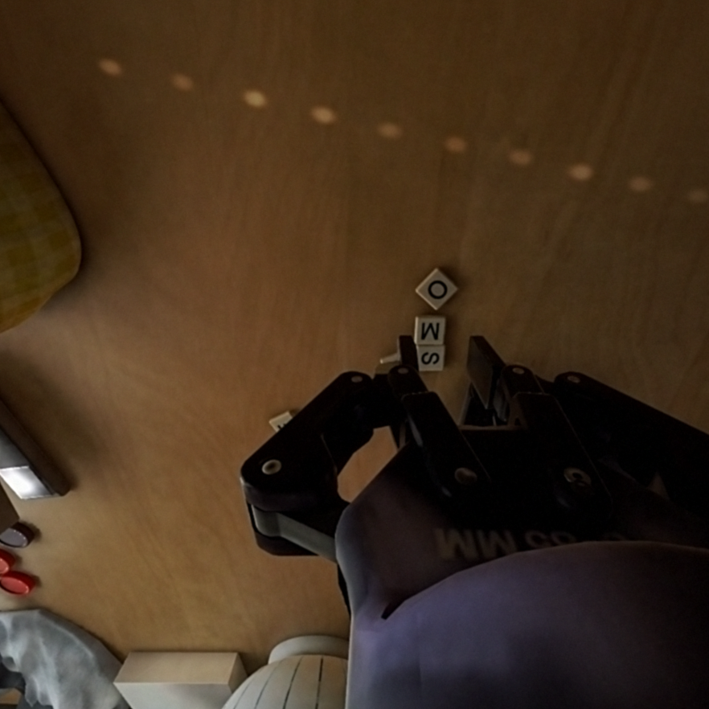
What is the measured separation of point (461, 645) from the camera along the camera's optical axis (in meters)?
0.036

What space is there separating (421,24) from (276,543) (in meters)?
0.209

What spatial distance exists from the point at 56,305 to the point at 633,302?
35.9 cm

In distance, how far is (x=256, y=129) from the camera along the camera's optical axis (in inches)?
6.15

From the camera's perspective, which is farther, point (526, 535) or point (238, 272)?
point (238, 272)

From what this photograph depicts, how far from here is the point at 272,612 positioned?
0.358 meters

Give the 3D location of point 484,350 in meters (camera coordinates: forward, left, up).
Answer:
(0.142, -0.061, 0.003)

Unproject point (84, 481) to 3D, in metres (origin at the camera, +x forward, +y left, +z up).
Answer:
(0.281, 0.220, -0.102)

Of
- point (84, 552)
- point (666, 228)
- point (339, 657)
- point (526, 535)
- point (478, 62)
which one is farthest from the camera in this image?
point (339, 657)

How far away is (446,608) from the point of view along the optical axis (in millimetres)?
40

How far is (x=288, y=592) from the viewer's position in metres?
0.339

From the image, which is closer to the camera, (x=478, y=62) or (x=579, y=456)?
(x=579, y=456)

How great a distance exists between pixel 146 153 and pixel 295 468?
183 mm

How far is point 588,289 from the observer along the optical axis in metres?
0.179

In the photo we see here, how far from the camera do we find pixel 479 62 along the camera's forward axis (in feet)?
0.446

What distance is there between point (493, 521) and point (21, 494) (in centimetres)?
36.7

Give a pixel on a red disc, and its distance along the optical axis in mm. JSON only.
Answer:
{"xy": [4, 560], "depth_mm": 327}

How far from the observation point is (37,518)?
30.6 cm

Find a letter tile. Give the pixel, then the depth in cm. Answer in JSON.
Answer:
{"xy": [438, 285], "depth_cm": 18.0}
